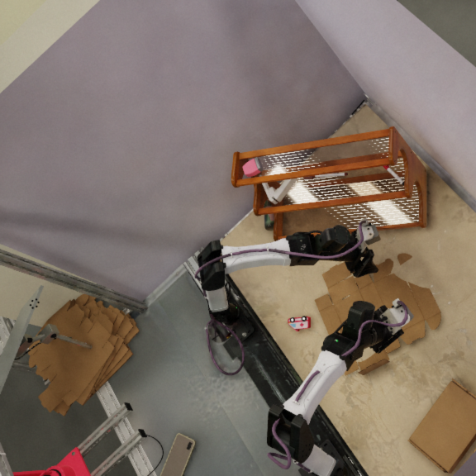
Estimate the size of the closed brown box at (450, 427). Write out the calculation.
True span ≈ 20.5 cm
Opposite edges: (428, 458), (474, 394)
Span in pixels = sqrt((474 - 428)^2 + (458 - 394)^2) = 79 px
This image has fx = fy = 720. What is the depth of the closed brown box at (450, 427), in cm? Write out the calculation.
Depth = focal length * true span / span in pixels = 720 * 20.5 / 79 = 186.8 cm
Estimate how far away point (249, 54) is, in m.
1.974
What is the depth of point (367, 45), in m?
1.425
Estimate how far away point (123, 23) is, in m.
1.703
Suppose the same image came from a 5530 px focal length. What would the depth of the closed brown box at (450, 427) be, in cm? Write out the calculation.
Depth = focal length * true span / span in pixels = 5530 * 20.5 / 79 = 1435.0 cm
